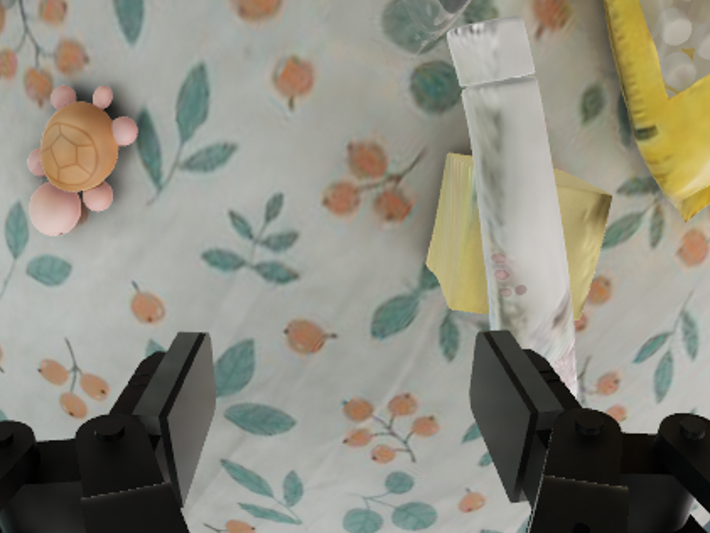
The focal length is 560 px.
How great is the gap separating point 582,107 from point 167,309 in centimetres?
27.4

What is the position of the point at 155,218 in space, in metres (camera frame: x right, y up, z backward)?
(-0.114, 0.026, -0.304)

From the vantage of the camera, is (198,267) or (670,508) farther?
(198,267)

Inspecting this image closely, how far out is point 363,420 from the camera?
1.170 feet

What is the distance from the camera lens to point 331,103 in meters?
0.288

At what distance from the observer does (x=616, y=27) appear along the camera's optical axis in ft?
0.879

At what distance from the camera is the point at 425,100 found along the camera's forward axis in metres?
0.290

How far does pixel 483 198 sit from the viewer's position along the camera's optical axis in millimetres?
220

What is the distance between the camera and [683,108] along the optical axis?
0.262 metres

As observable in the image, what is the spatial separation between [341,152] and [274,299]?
9.5cm

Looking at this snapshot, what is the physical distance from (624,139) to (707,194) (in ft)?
0.228

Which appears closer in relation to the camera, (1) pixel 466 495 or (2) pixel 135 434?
(2) pixel 135 434

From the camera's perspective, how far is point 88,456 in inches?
2.98

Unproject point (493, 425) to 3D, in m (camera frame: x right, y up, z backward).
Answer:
(0.030, -0.035, -0.114)

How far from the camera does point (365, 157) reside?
29.9cm

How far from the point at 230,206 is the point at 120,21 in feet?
0.402

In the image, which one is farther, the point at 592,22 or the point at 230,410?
the point at 230,410
